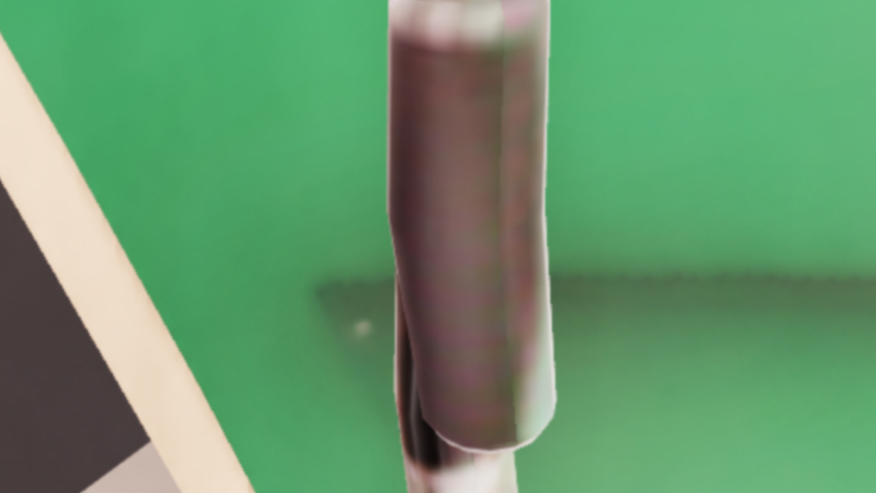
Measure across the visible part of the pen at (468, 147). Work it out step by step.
Real size ≈ 1.1 cm
Edges: (386, 149), (546, 147)
Apparent size = √((546 − 386)² + (149 − 147)²) = 160 px
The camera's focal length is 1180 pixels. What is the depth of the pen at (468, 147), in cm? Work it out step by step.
Depth = focal length × real size ÷ apparent size = 1180 × 1.1 ÷ 160 = 8.1 cm
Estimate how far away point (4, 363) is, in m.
0.750
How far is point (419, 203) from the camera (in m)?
0.083
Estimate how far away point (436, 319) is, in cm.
8.7
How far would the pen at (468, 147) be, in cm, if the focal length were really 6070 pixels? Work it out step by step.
Depth = focal length × real size ÷ apparent size = 6070 × 1.1 ÷ 160 = 41.7 cm
